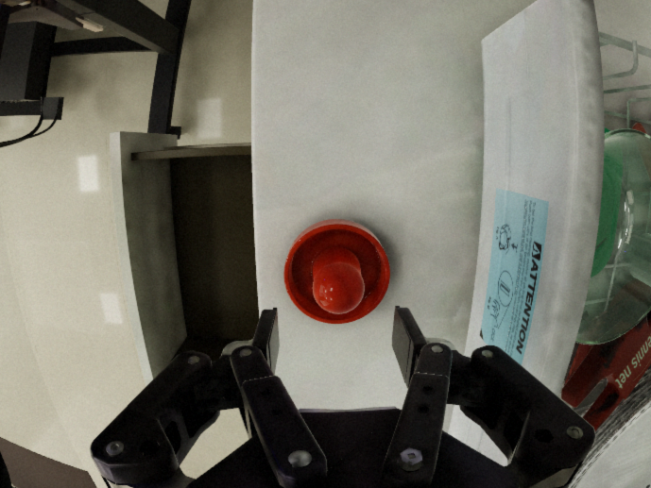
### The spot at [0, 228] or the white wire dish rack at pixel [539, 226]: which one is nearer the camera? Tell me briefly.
The white wire dish rack at pixel [539, 226].

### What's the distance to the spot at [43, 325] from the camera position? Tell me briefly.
Close to 123.0 centimetres.

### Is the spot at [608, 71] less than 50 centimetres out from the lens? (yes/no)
Yes

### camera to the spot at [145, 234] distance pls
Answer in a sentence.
The spot at [145, 234] sits about 52.8 centimetres away.

